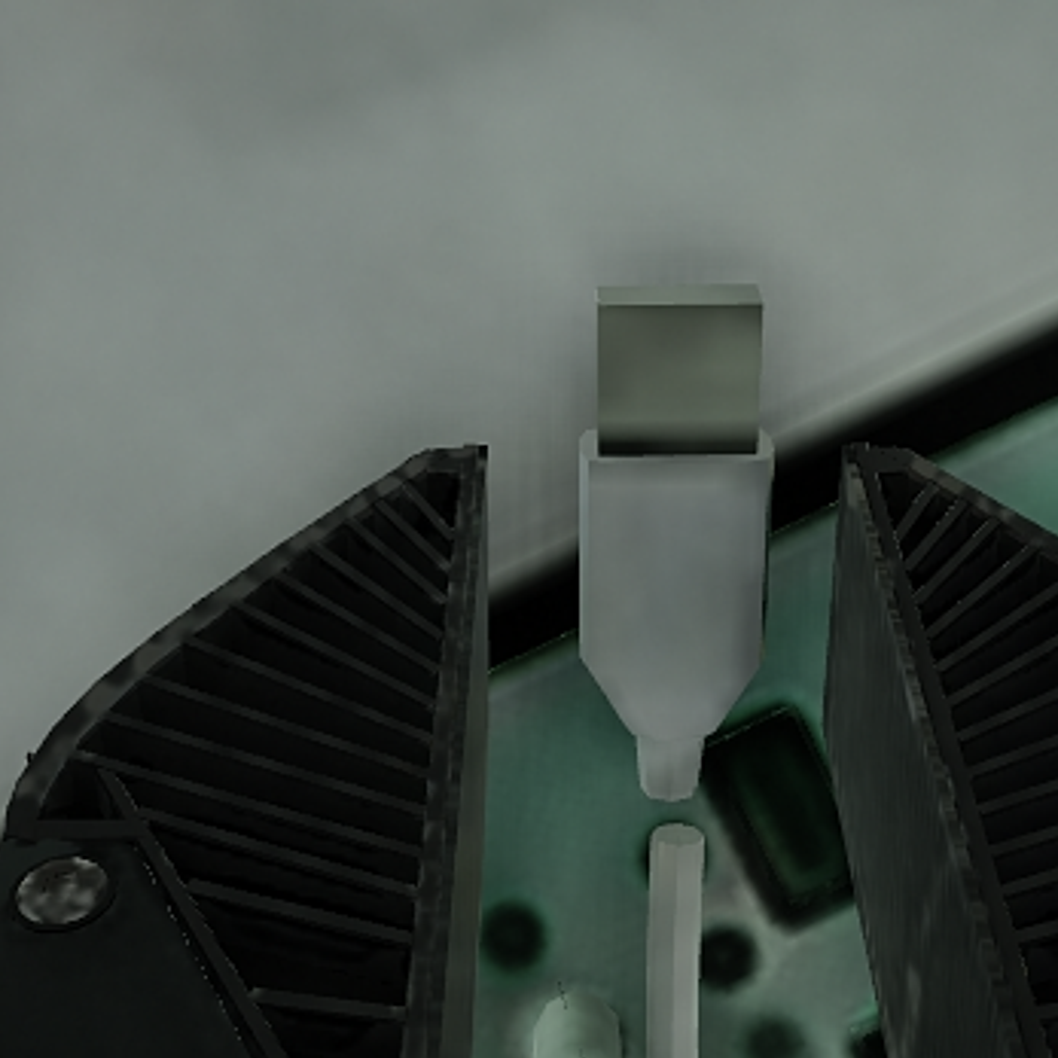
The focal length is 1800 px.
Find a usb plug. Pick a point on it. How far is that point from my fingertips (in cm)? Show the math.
Where the fingertips would meet: pixel (660, 581), depth: about 13.8 cm
Usb plug: pixel (669, 596), depth: about 13.9 cm
Ahead = object depth - fingertip depth = 13.9 - 13.8 = 0.1 cm
Right of the fingertips: about 0.1 cm
Down from the fingertips: about 0.1 cm
Total distance = sqrt(ahead^2 + right^2 + down^2) = sqrt(0.1^2 + 0.1^2 + 0.1^2) = 0.2 cm
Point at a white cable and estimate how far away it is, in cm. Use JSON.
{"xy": [669, 1044], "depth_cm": 14.5}
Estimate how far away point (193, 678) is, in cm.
11.1
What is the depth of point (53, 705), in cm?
15.1
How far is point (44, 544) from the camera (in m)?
0.15
